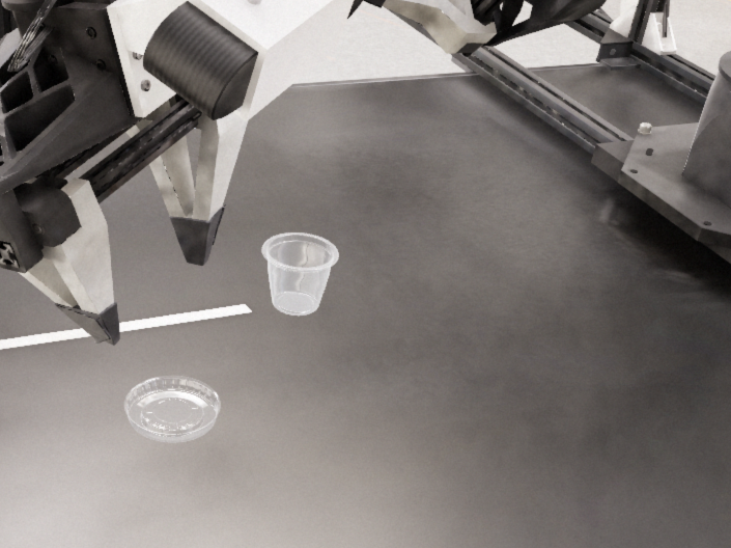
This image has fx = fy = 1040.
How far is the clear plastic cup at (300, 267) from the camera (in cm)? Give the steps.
True size ≈ 4.9 cm
Endpoints: (300, 232), (300, 315)
Size in the image = 315 − 232 = 83 px
Depth = focal length × true size ÷ size in the image = 1040 × 4.9 ÷ 83 = 61.4 cm
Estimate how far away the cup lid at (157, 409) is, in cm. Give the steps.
True size ≈ 4.6 cm
Endpoints: (124, 409), (219, 409)
Size in the image = 219 − 124 = 95 px
Depth = focal length × true size ÷ size in the image = 1040 × 4.6 ÷ 95 = 50.4 cm
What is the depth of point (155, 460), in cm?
49.0
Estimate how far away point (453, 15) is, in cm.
55.8
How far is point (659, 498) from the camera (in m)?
0.50
